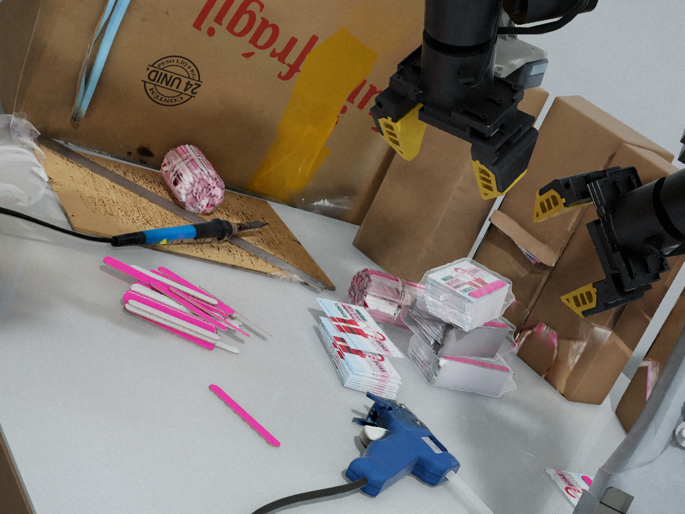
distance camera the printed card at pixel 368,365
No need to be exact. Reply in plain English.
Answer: The z-distance from the camera to the printed card at pixel 368,365 is 120 centimetres.
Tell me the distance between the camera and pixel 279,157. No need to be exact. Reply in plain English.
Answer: In camera coordinates, pixel 279,157 has a depth of 150 centimetres.
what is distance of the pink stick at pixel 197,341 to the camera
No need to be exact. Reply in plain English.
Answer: As far as I can tell, the pink stick at pixel 197,341 is 113 centimetres from the camera.
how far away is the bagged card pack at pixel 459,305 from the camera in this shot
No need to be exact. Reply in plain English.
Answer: The bagged card pack at pixel 459,305 is at a depth of 123 centimetres.
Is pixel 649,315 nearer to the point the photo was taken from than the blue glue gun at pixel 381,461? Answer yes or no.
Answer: no
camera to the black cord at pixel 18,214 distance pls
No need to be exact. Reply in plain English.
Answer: In this image, the depth of the black cord at pixel 18,214 is roughly 117 centimetres.
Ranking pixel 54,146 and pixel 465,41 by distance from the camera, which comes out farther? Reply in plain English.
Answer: Between pixel 54,146 and pixel 465,41, the object deeper in the scene is pixel 54,146.
